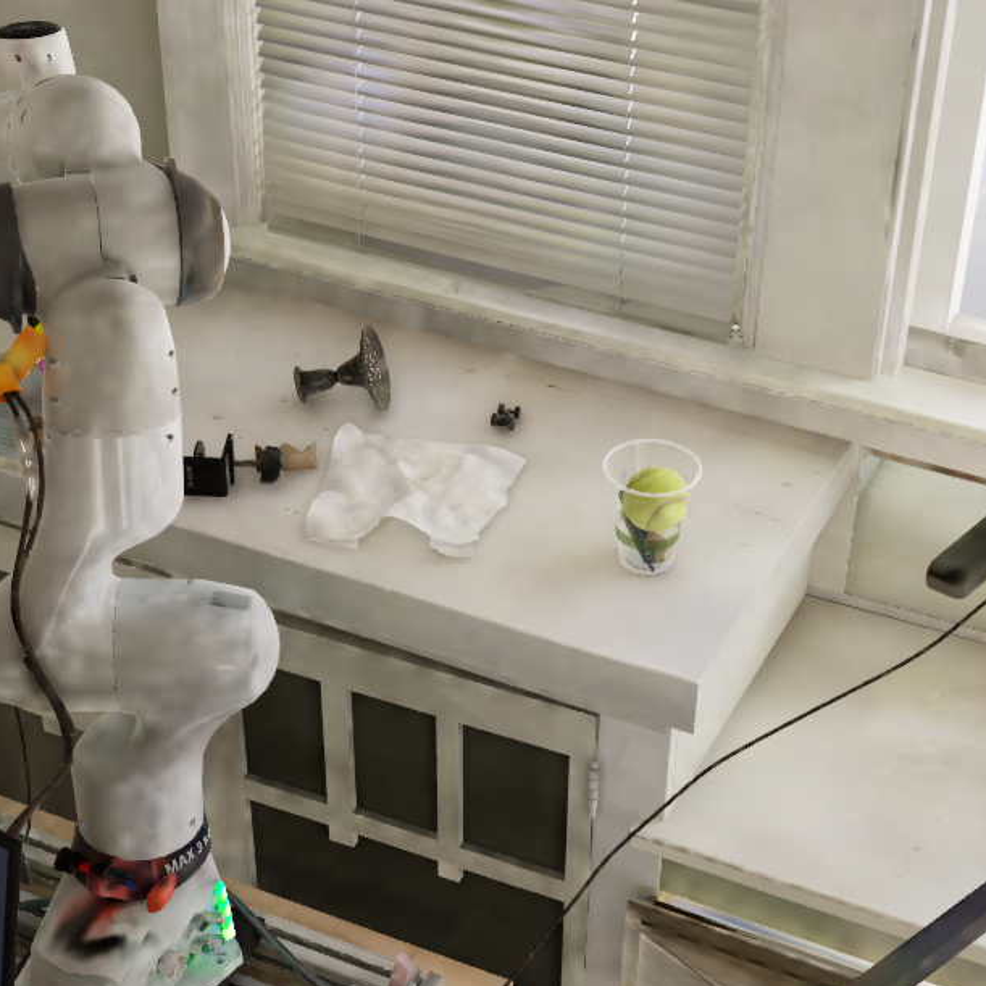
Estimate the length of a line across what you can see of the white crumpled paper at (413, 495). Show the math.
Real size ~ 18.2 cm
Opposite edges: (324, 481), (498, 509)
Apparent size = sqrt((498 - 324)**2 + (509 - 481)**2) = 176 px
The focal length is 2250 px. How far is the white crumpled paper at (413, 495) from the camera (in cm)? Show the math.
Distance from the camera = focal length * real size / apparent size = 2250 * 18.2 / 176 = 232.7 cm
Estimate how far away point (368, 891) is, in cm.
251.3
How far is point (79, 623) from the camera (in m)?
1.793
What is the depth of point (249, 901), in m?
2.159
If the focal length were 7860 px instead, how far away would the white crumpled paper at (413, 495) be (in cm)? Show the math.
Distance from the camera = focal length * real size / apparent size = 7860 * 18.2 / 176 = 812.8 cm
